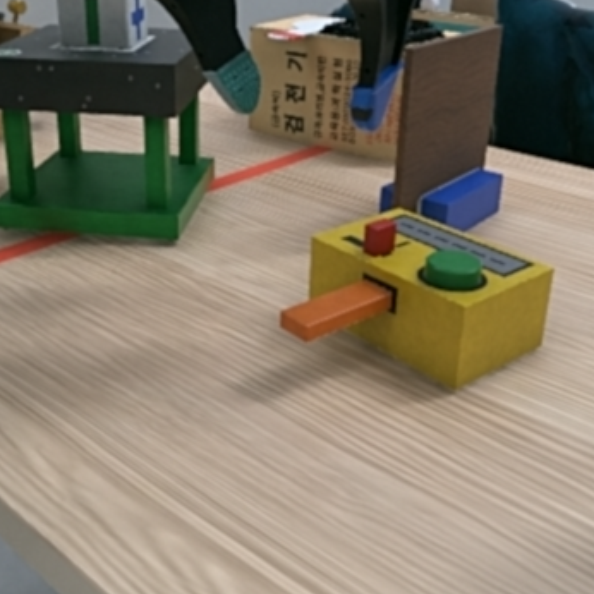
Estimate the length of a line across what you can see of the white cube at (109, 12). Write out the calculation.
True size ~ 6.0 cm
Endpoints: (58, 12), (145, 12)
Size in the image = 145 - 58 = 87 px
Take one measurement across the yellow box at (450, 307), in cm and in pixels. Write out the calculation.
True size ~ 12.7 cm
Endpoints: (310, 254), (542, 343)
Size in the image = sqrt((542 - 310)**2 + (343 - 254)**2) = 248 px
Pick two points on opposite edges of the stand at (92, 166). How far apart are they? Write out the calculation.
True size ~ 12.2 cm
Endpoints: (90, 235), (96, 48)
Size in the image = sqrt((96 - 90)**2 + (235 - 48)**2) = 187 px
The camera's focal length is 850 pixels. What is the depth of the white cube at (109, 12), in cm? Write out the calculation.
Distance = focal length * true size / size in the image = 850 * 6.0 / 87 = 58.6 cm
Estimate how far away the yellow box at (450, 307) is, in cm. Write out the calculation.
Distance = focal length * true size / size in the image = 850 * 12.7 / 248 = 43.5 cm
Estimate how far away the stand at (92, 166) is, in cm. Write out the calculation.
Distance = focal length * true size / size in the image = 850 * 12.2 / 187 = 55.5 cm
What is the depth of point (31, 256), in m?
0.55
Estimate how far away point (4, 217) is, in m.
0.57
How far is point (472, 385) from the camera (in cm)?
41.0
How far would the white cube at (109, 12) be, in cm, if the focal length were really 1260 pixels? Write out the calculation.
Distance = focal length * true size / size in the image = 1260 * 6.0 / 87 = 86.9 cm
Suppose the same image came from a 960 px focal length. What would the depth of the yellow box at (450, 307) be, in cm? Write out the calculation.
Distance = focal length * true size / size in the image = 960 * 12.7 / 248 = 49.2 cm
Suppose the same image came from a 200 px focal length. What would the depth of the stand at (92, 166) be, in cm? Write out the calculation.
Distance = focal length * true size / size in the image = 200 * 12.2 / 187 = 13.0 cm
